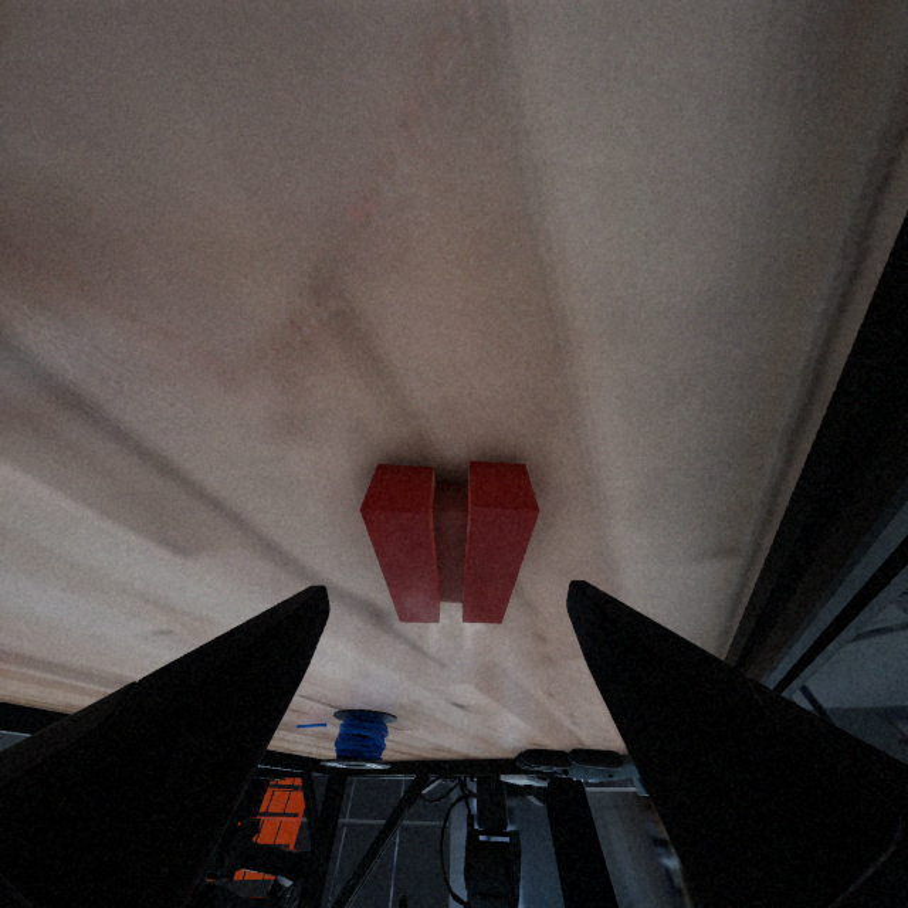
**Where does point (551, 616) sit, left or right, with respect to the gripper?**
Should be right.

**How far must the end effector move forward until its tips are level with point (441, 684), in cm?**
9.3 cm along the approach axis.

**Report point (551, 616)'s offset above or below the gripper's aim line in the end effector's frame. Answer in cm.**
You'd move 6.3 cm down.

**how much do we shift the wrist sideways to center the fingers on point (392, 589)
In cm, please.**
My estimate is 1.9 cm to the left.

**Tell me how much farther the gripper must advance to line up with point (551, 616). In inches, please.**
1.9 in.

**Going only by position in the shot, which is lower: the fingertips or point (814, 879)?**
Point (814, 879) is lower in the shot.

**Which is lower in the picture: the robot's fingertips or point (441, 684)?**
In the picture, point (441, 684) appears lower than the robot's fingertips.

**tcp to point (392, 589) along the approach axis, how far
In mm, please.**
I'd say 10 mm.

